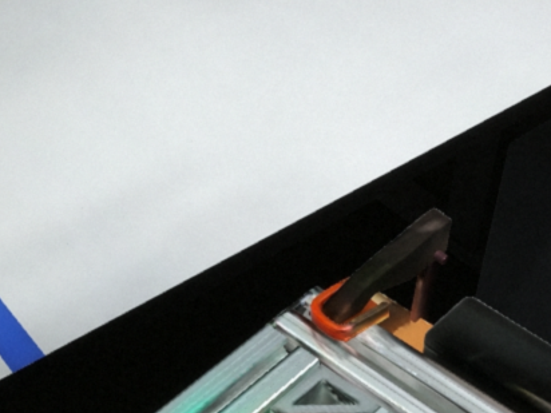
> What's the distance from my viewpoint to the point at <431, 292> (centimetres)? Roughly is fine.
57 centimeters
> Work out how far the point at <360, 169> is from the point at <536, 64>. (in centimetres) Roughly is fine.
23 centimeters
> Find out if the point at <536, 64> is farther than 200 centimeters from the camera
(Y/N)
N
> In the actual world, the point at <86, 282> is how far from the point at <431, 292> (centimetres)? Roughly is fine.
25 centimeters
